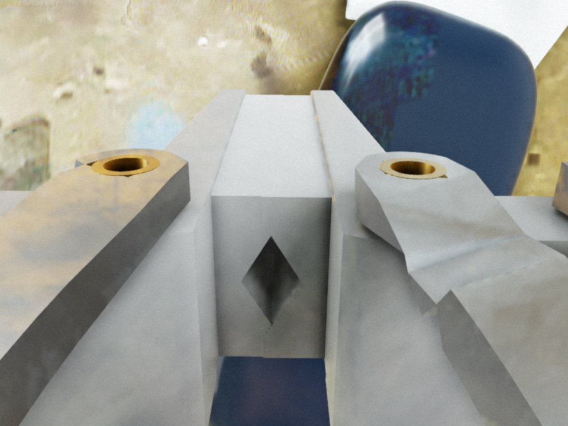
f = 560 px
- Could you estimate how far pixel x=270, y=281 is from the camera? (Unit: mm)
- 74 millimetres
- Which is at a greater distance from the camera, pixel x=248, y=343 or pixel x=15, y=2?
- Pixel x=15, y=2
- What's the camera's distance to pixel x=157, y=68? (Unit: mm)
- 176 millimetres
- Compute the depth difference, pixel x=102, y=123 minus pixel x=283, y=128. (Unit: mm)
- 89 millimetres
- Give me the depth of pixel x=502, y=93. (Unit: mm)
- 144 millimetres
